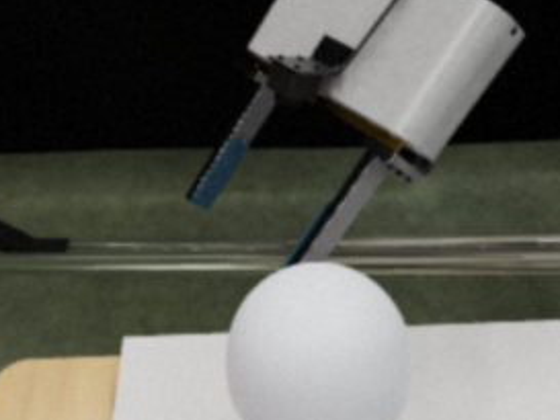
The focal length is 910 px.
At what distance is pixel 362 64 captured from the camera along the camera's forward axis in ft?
1.829

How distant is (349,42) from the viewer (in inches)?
22.37

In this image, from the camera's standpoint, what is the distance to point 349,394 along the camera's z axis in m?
0.386

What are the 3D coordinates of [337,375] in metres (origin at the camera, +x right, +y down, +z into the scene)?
(0.024, 0.070, 0.383)

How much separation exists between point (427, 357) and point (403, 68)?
0.196m

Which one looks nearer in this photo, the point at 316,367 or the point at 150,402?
the point at 316,367

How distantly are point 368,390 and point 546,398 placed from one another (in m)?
0.239

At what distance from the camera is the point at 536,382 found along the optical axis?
59.4cm

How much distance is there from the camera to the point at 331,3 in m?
0.586

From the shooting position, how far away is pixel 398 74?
540 mm

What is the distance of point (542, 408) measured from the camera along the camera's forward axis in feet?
1.900

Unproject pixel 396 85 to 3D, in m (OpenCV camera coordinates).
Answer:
(0.066, -0.070, 0.538)

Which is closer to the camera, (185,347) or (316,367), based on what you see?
(316,367)

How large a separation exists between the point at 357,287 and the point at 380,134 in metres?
0.160

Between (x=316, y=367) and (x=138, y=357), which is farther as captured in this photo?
(x=138, y=357)

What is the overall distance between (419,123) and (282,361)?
19.8 cm

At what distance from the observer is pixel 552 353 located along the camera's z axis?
610mm

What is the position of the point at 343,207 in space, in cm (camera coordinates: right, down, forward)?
(3.8, -0.1, 55.2)

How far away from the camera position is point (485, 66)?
1.749ft

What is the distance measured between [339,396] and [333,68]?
0.797 feet
